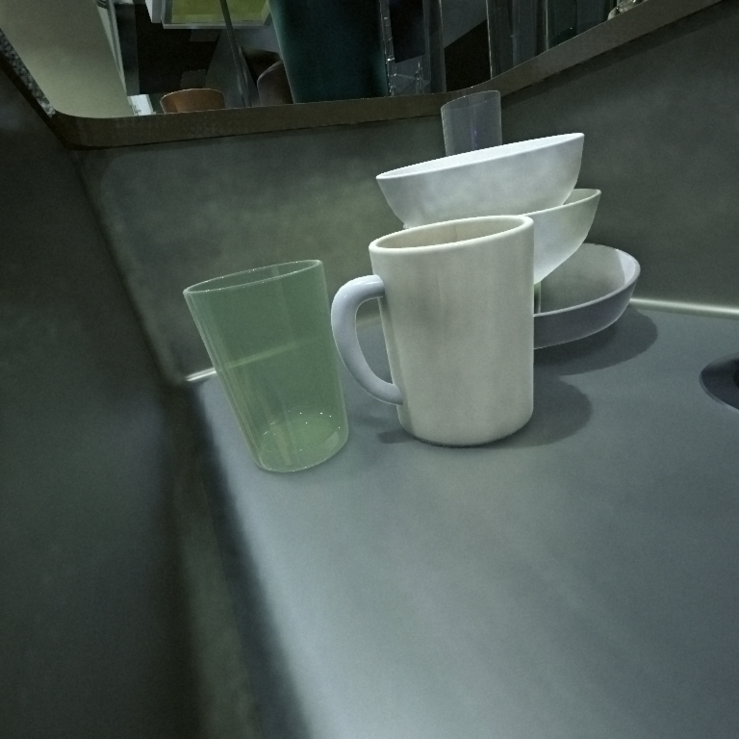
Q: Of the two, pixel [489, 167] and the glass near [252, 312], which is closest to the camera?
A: the glass near [252, 312]
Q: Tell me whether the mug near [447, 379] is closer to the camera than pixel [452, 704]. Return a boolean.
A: false
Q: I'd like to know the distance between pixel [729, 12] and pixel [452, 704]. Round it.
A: 40 cm
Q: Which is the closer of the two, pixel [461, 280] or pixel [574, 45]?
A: pixel [461, 280]
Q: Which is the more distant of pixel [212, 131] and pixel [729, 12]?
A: pixel [212, 131]
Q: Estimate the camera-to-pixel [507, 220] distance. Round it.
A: 22 cm
